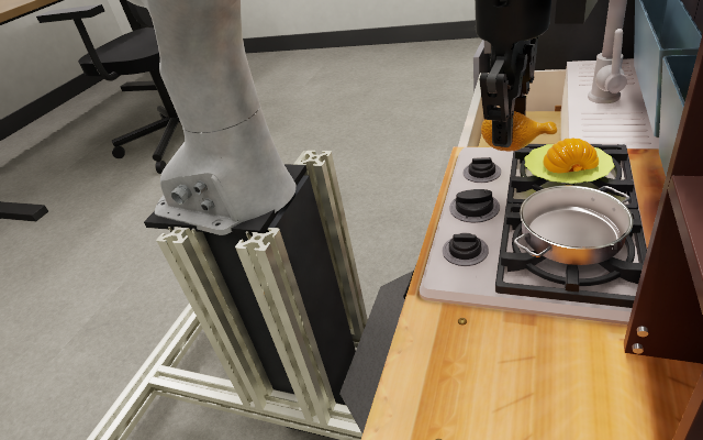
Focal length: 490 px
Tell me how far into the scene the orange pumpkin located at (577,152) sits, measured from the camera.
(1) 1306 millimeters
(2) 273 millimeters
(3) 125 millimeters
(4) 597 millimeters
(4) 597 millimeters
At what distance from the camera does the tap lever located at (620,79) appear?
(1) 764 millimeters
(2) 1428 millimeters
(1) 764 millimeters
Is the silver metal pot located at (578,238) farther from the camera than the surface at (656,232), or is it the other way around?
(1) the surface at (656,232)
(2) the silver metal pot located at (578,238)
(2) the silver metal pot located at (578,238)
